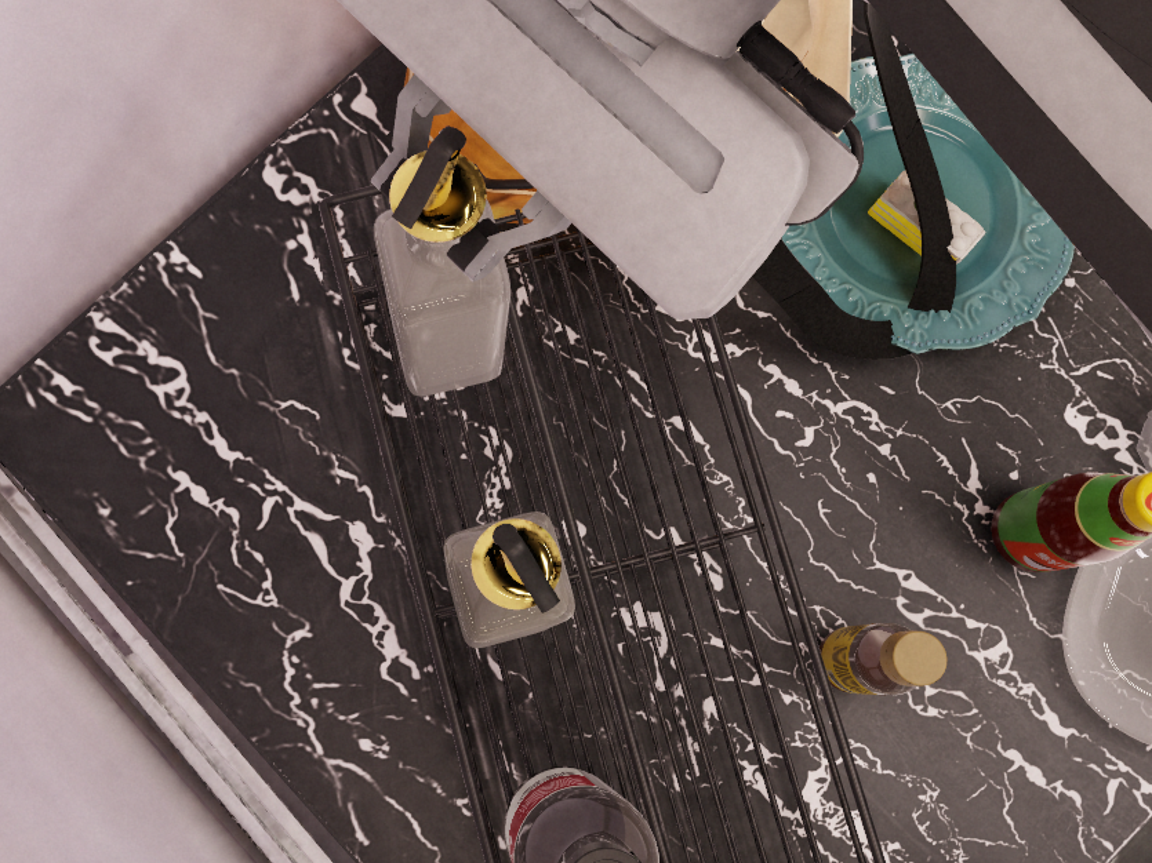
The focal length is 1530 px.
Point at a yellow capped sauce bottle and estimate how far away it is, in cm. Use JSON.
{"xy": [1047, 516], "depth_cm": 88.8}
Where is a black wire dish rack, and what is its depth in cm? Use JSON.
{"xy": [447, 684], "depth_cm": 73.8}
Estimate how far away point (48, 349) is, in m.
1.04
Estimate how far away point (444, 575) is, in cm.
99.5
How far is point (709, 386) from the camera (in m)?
1.01
